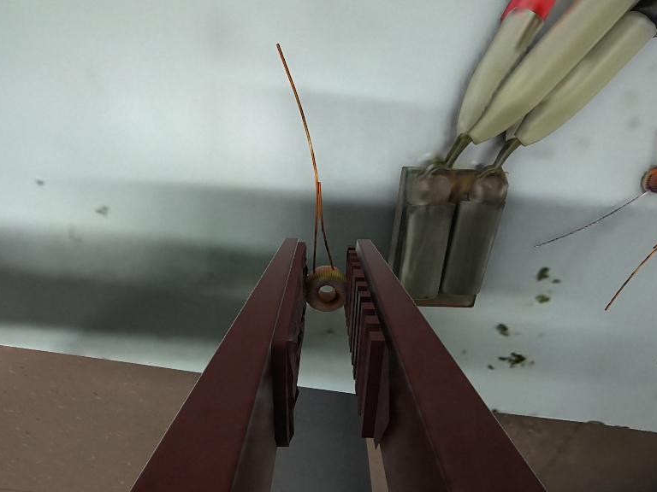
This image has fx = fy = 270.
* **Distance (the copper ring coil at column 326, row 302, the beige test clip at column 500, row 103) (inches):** 3.5
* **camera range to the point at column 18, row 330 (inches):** 5.7
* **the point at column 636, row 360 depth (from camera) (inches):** 6.3
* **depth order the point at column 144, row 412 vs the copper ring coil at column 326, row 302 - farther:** point at column 144, row 412
